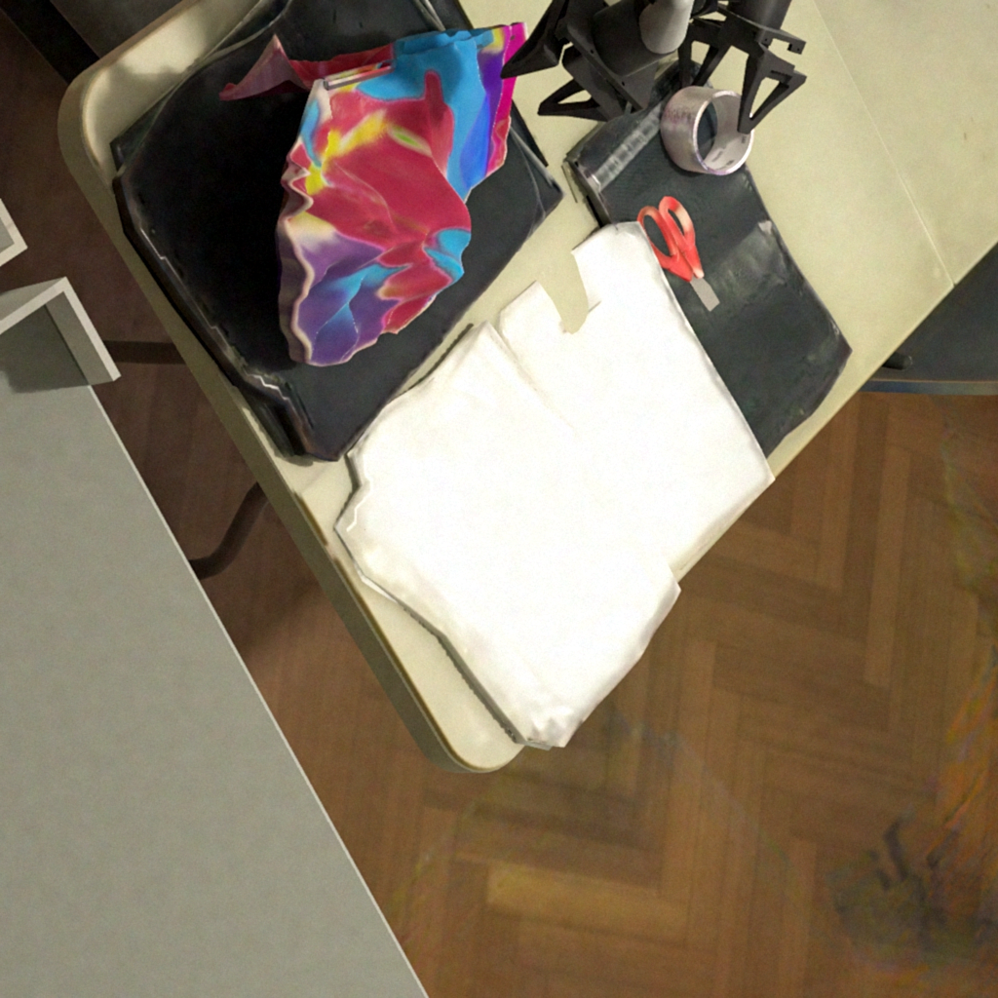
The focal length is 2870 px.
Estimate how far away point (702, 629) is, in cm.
382.6
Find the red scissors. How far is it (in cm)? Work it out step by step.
Location: (688, 256)
Edges: (658, 210), (708, 309)
Size in the image = √((708 - 658)² + (309 - 210)²) = 111 px
Actual size ≈ 11.4 cm
Depth = focal length × actual size / size in the image = 2870 × 11.4 / 111 = 294.8 cm
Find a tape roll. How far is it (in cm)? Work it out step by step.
Location: (685, 104)
Edges: (660, 123), (753, 136)
Size in the image = √((753 - 660)² + (136 - 123)²) = 94 px
Actual size ≈ 9.4 cm
Depth = focal length × actual size / size in the image = 2870 × 9.4 / 94 = 287.0 cm
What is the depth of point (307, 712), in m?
3.385
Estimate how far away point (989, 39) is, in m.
3.196
